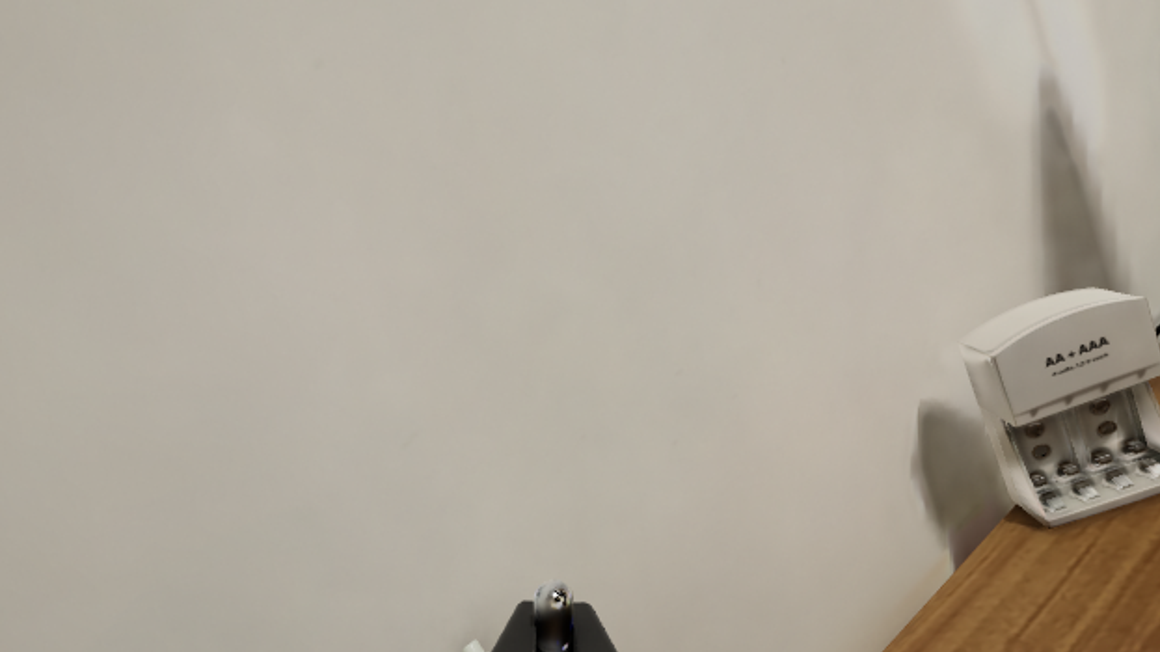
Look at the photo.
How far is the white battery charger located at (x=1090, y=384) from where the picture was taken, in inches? Approx. 10.5in
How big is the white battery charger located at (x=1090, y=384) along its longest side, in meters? Approx. 0.113m
